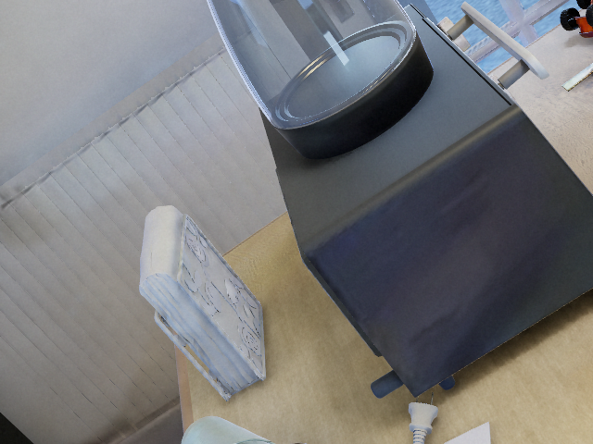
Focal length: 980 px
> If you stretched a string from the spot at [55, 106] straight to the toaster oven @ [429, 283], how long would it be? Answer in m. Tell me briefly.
That's roughly 1.61 m.
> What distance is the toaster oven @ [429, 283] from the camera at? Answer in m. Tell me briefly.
0.80 m.
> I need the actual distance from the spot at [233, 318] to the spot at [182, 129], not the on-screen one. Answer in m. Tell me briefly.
~1.29 m
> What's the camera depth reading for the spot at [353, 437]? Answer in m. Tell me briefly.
0.90 m.
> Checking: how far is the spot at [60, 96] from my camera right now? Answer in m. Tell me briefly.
I'd say 2.23 m.
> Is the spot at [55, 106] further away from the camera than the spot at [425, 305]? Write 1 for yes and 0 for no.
1
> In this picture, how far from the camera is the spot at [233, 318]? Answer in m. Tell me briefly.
I'd estimate 1.07 m.
